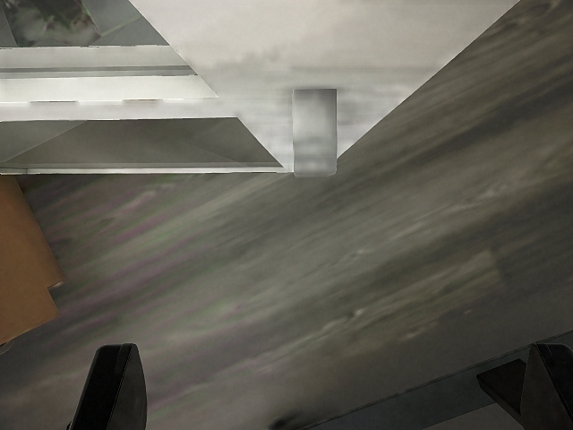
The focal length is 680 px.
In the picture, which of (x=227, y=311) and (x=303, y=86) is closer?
(x=303, y=86)

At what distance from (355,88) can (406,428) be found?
1.24 metres

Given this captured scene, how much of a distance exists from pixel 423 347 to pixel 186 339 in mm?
491

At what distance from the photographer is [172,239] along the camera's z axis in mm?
1420

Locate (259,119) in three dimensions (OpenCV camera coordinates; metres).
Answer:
(-0.012, -0.041, 0.292)

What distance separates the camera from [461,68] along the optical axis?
4.561 feet

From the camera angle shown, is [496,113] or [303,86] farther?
[496,113]

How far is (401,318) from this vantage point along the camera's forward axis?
141.3cm

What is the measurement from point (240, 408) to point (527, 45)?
0.95 meters

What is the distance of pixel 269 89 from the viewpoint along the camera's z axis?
0.668 ft

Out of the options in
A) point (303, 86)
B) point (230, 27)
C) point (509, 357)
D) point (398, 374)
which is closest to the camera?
point (230, 27)

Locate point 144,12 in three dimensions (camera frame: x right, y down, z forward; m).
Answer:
(-0.023, -0.033, 0.111)

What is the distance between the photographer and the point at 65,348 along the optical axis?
143.4 cm

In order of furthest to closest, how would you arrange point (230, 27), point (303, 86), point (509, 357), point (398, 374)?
point (398, 374) > point (509, 357) > point (303, 86) > point (230, 27)

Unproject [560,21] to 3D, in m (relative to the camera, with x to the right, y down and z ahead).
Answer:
(0.552, -0.390, 1.381)

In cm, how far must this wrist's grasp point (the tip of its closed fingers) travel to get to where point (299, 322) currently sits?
127.8

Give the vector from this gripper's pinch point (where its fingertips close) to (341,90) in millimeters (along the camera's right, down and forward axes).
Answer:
(7, -67, 52)

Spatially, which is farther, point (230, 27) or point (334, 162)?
point (334, 162)

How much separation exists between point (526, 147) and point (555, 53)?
19.7 cm

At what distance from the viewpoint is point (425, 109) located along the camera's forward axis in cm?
139.5

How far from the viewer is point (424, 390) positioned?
133.4 cm

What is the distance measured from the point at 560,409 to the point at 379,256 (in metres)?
1.29

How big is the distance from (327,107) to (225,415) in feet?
4.31

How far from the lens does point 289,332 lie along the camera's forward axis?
1.42 metres

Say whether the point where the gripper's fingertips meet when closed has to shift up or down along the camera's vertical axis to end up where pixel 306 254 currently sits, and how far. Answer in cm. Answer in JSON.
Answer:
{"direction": "down", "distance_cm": 5.3}

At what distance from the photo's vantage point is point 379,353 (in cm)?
141.7

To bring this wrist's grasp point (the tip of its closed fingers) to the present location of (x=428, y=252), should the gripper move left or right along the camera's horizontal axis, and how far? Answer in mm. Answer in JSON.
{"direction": "right", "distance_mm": 282}
